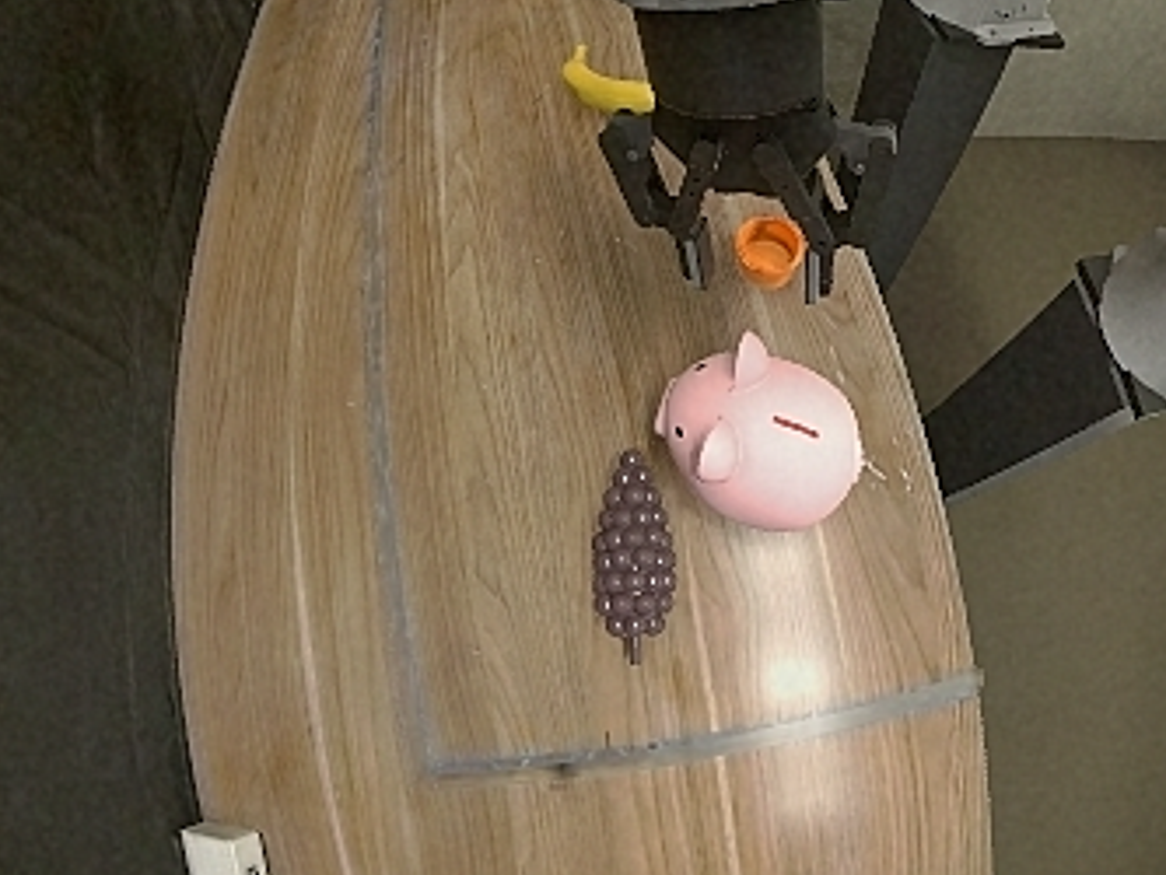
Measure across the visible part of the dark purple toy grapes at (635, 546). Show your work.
Real span ≈ 15.8 cm
Endpoints: (635, 448), (635, 664)
Span in the image = 664 - 448 = 216 px
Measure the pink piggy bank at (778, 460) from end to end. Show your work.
Real span ≈ 12.9 cm
Endpoints: (714, 357), (816, 521)
Span in the image = √((816 - 714)² + (521 - 357)²) = 193 px
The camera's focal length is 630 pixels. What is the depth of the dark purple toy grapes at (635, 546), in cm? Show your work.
Depth = focal length × real span / span in the image = 630 × 15.8 / 216 = 46.1 cm
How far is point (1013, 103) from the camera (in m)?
1.348
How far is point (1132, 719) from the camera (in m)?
1.056
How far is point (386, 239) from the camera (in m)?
0.598
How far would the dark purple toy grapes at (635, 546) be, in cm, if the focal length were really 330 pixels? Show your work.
Depth = focal length × real span / span in the image = 330 × 15.8 / 216 = 24.1 cm
